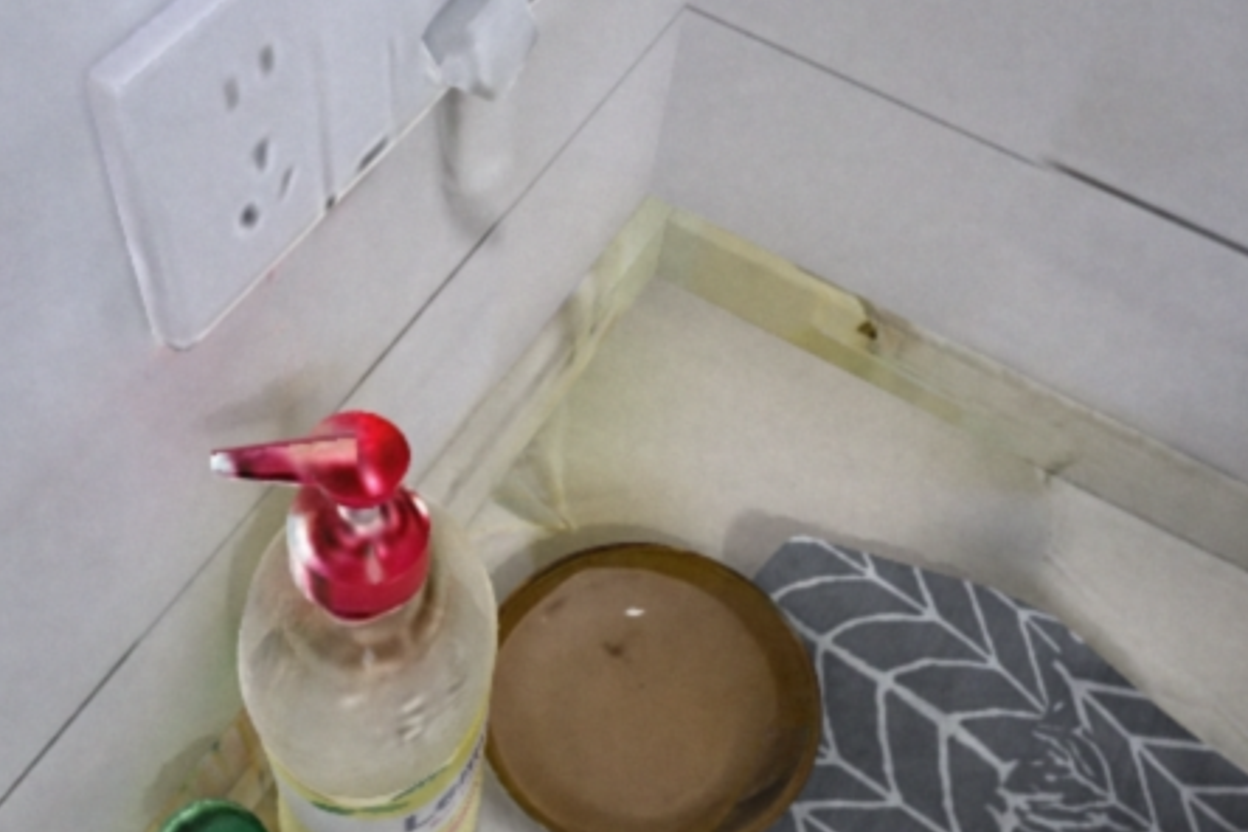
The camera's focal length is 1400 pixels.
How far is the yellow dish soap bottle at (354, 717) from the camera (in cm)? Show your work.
True size ~ 6.8 cm
Edges: (261, 741), (491, 684)
Size in the image = sqrt((491 - 261)**2 + (741 - 684)**2) = 237 px
Distance from the camera = focal length * true size / size in the image = 1400 * 6.8 / 237 = 40.2 cm
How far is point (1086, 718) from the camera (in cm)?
57.8
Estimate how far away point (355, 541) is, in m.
0.360
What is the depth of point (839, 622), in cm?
57.9
